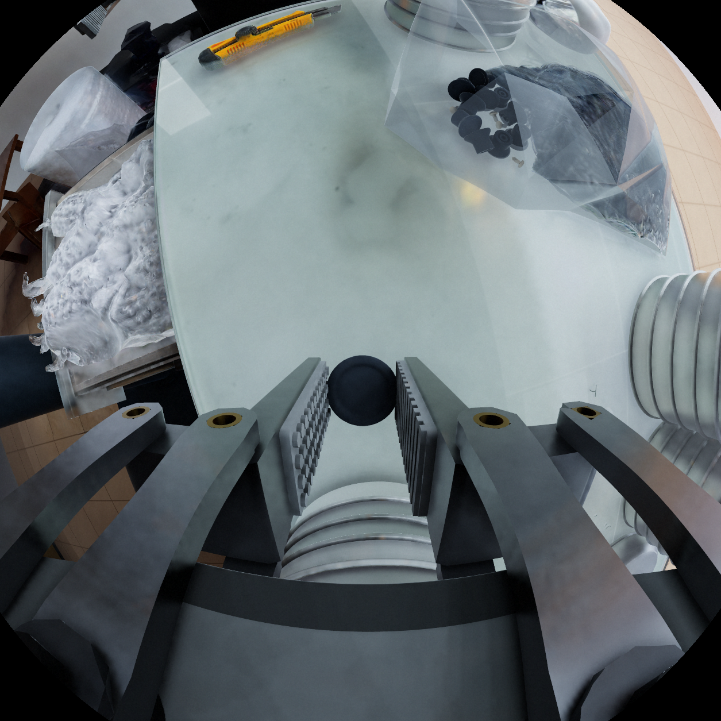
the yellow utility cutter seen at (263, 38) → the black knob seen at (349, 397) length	36.2 centimetres
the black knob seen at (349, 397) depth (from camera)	10.3 centimetres
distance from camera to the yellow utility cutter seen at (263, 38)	17.0 centimetres
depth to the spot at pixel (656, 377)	17.5 centimetres
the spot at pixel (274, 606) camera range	1.9 centimetres
